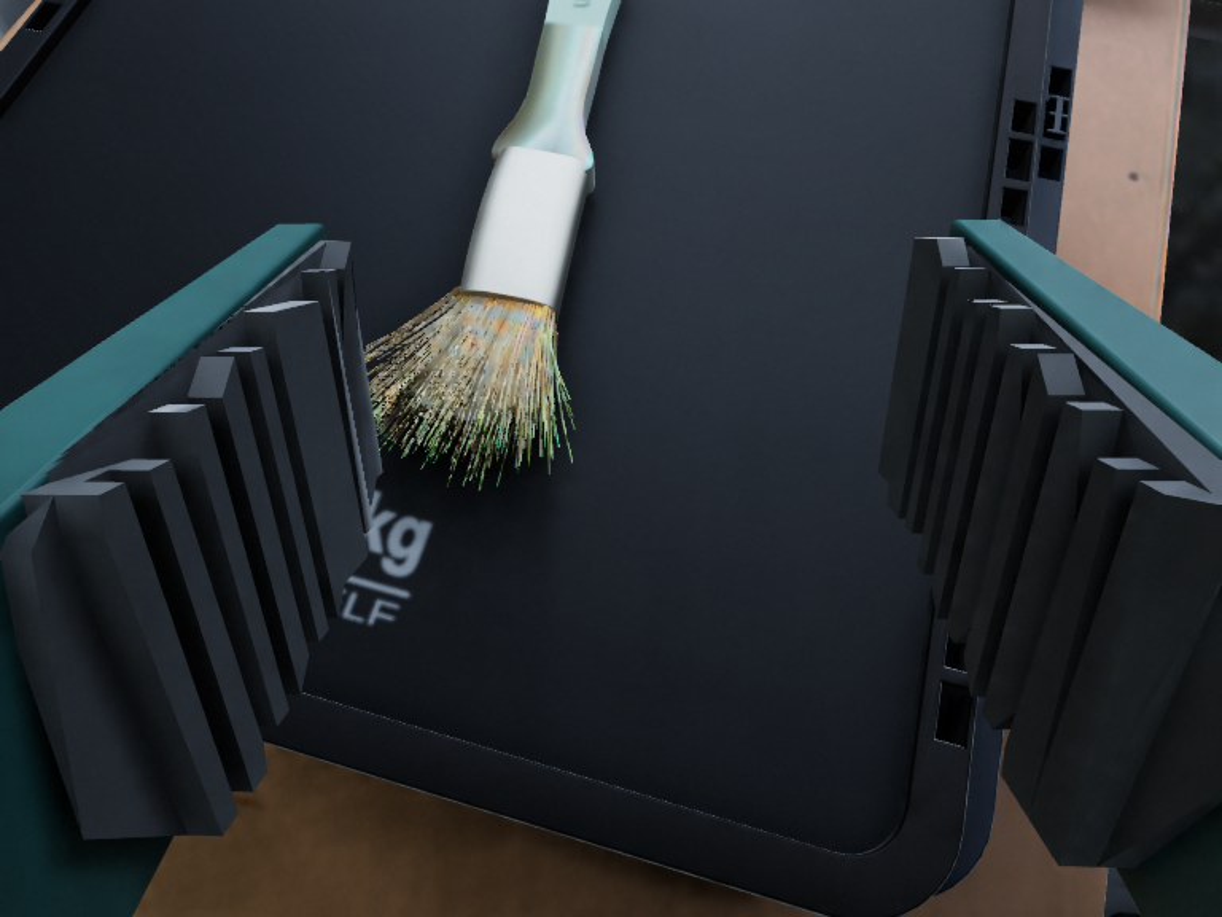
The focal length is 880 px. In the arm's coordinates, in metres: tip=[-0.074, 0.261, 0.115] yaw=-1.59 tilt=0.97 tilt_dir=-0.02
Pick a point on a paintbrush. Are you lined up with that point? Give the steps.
Paintbrush: pixel (524, 185)
Spot straight below the gripper: (632, 615)
Error right in the picture ≈ -0.024 m
Error up in the picture ≈ 0.089 m
Picture right, in the arm's axes = (cos(yaw), sin(yaw)) = (cos(-1.59), sin(-1.59)) = (-0.019, -1.000)
Picture up, in the arm's axes = (-sin(yaw), cos(yaw)) = (1.000, -0.019)
Move = error right * picture right + error up * picture up = -0.024 * (-0.019, -1.000) + 0.089 * (1.000, -0.019) = (0.089, 0.022) m
Goal = tip + move = (-0.074, 0.261) + (0.089, 0.022) = (0.015, 0.283) m
Length of the move = sqrt(0.089^2 + 0.022^2) = 0.092 m
Lined up (within 0.02 m)? 0.092 >= 0.02, so no
